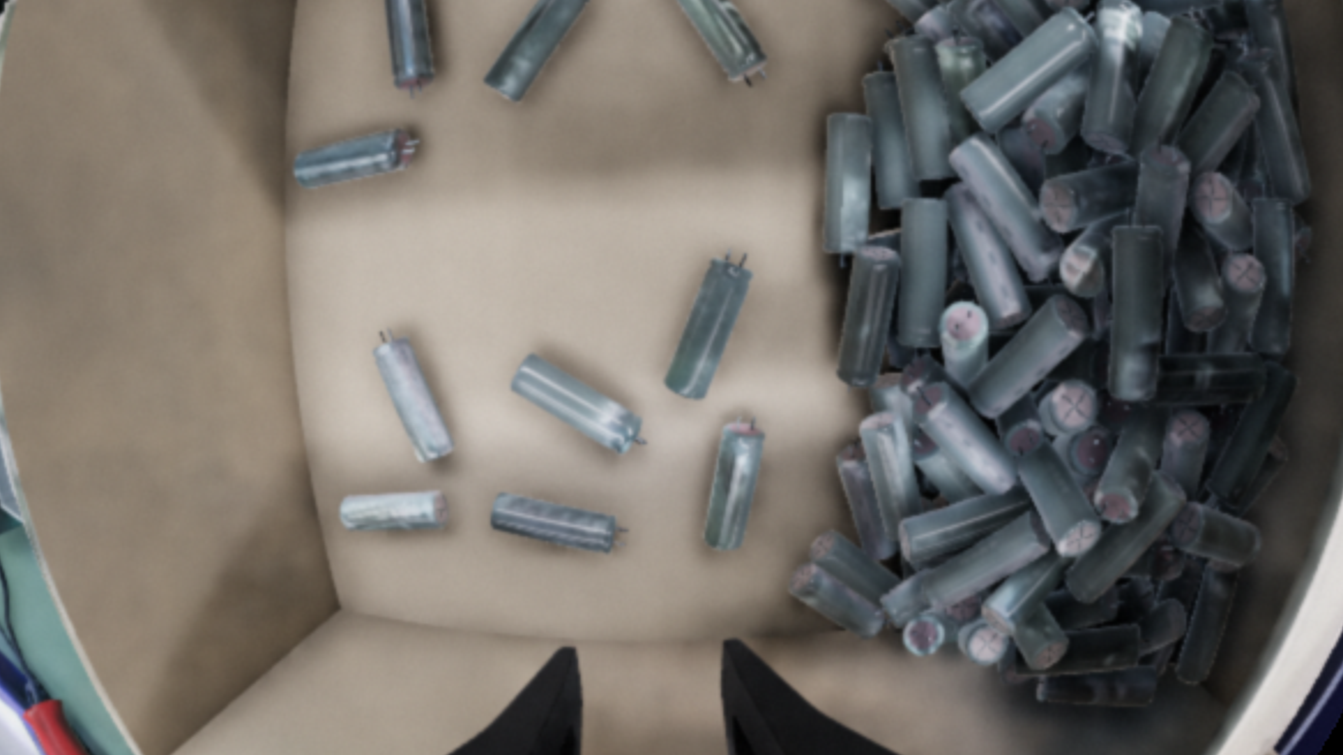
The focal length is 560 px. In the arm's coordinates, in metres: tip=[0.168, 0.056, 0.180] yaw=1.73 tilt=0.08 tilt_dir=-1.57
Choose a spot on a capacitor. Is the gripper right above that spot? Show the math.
Capacitor: pixel (738, 482)
Going straight down, the gripper lands at: (661, 475)
Error right in the picture ≈ 0.023 m
Error up in the picture ≈ 0.003 m
Picture right, in the arm's axes = (cos(yaw), sin(yaw)) = (cos(1.73), sin(1.73)) = (-0.159, 0.987)
Picture up, in the arm's axes = (-sin(yaw), cos(yaw)) = (-0.987, -0.159)
Move = error right × picture right + error up × picture up = 0.023 × (-0.159, 0.987) + 0.003 × (-0.987, -0.159) = (-0.007, 0.022) m
Goal = tip + move = (0.168, 0.056) + (-0.007, 0.022) = (0.161, 0.078) m
Distance to move = √((-0.007)² + 0.022²) = 0.023 m
Lined up (within 0.02 m)? 0.023 ≥ 0.02, so no
